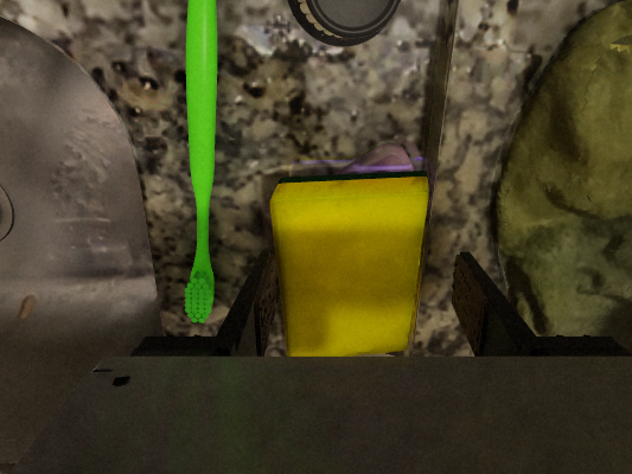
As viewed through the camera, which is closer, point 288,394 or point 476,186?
point 288,394

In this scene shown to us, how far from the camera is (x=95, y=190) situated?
0.457 m

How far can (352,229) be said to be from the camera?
0.232 meters

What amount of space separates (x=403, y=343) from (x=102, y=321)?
0.315 m

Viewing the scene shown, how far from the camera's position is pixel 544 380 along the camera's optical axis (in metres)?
0.116

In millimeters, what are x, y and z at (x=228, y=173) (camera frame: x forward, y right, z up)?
(255, -45, 33)

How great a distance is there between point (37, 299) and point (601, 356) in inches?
19.73

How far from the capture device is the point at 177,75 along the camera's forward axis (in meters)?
0.233

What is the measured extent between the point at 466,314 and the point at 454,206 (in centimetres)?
7.1

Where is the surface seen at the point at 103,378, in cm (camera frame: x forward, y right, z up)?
(12.2, -5.1, -3.4)

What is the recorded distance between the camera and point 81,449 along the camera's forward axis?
0.331 feet

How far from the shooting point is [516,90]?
221 mm

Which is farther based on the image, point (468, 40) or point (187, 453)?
point (468, 40)

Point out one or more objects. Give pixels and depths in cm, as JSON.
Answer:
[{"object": "yellow sponge", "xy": [324, 250], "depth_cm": 23.9}, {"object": "green toothbrush", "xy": [198, 12], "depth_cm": 21.1}]

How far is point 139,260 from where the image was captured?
490 mm

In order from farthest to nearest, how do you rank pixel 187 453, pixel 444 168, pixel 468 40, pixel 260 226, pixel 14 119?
pixel 14 119
pixel 260 226
pixel 444 168
pixel 468 40
pixel 187 453

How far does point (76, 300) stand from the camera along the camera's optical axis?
49.1cm

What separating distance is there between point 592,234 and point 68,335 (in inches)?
16.94
